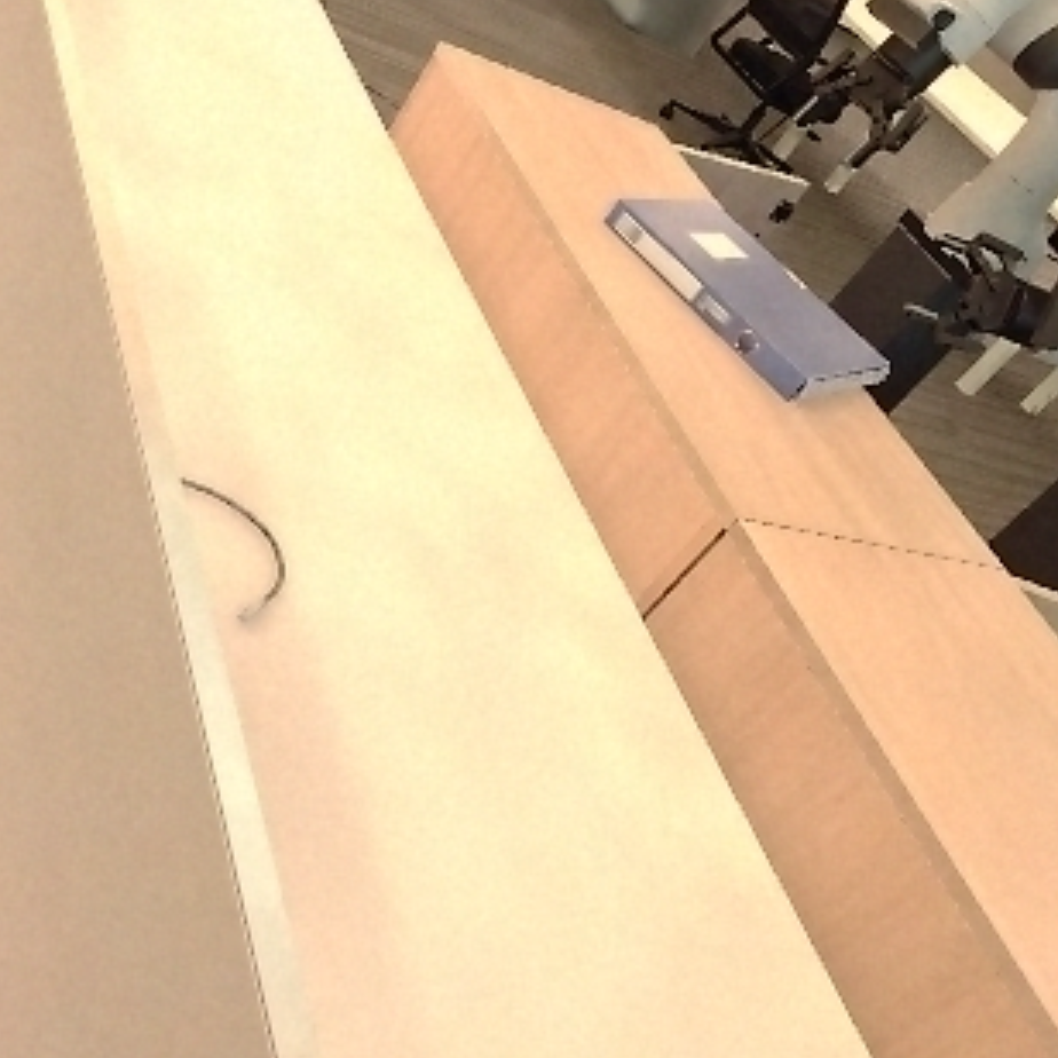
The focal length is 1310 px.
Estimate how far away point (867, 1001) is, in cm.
101.4
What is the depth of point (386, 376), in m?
1.397
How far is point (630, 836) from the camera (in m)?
1.055
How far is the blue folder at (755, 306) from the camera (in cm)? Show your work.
Physical span ≈ 33.2 cm
Edge pixels: (638, 199), (844, 388)
Apparent span = √((844 − 638)² + (388 − 199)²) = 280 px
Distance from the camera = focal length × physical span / apparent span = 1310 × 33.2 / 280 = 155.3 cm
